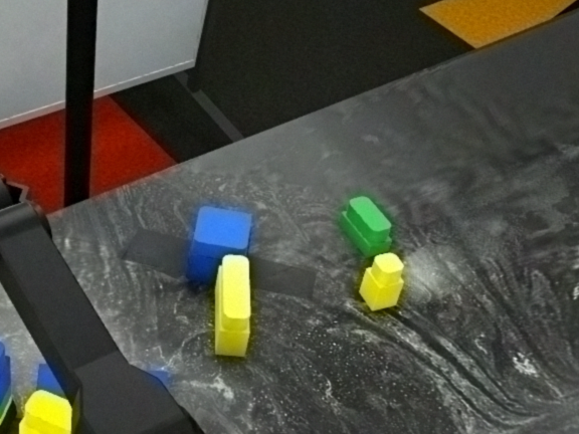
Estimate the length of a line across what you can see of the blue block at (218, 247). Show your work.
Physical size ~ 8.3 cm
Opposite edges: (213, 283), (225, 210)
Size in pixels = sqrt((225 - 213)**2 + (283 - 210)**2) = 74 px
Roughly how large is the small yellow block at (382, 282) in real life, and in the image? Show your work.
Physical size ~ 6.7 cm
Opposite edges: (373, 310), (392, 253)
Size in pixels = sqrt((392 - 373)**2 + (310 - 253)**2) = 60 px
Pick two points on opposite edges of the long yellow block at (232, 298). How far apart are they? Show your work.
Physical size ~ 10.9 cm
Opposite edges: (232, 255), (232, 355)
Size in pixels = 355 - 255 = 100 px
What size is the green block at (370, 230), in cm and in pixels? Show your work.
Physical size ~ 7.1 cm
Opposite edges: (348, 204), (387, 251)
Size in pixels = sqrt((387 - 348)**2 + (251 - 204)**2) = 61 px
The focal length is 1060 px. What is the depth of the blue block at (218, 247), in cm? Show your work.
Distance from the camera = focal length * physical size / size in pixels = 1060 * 8.3 / 74 = 118.9 cm
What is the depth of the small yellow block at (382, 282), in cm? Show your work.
Distance from the camera = focal length * physical size / size in pixels = 1060 * 6.7 / 60 = 118.4 cm
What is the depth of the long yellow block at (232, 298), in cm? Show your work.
Distance from the camera = focal length * physical size / size in pixels = 1060 * 10.9 / 100 = 115.5 cm
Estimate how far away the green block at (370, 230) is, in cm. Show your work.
Distance from the camera = focal length * physical size / size in pixels = 1060 * 7.1 / 61 = 123.4 cm
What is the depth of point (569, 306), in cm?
121.9
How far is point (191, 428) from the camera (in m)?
0.69
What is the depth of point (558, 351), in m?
1.17
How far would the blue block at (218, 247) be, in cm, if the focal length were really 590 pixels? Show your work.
Distance from the camera = focal length * physical size / size in pixels = 590 * 8.3 / 74 = 66.2 cm
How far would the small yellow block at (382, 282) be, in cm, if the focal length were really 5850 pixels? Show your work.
Distance from the camera = focal length * physical size / size in pixels = 5850 * 6.7 / 60 = 653.2 cm
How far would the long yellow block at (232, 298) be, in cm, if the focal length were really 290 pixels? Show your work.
Distance from the camera = focal length * physical size / size in pixels = 290 * 10.9 / 100 = 31.6 cm
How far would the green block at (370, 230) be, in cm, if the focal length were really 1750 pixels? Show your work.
Distance from the camera = focal length * physical size / size in pixels = 1750 * 7.1 / 61 = 203.7 cm
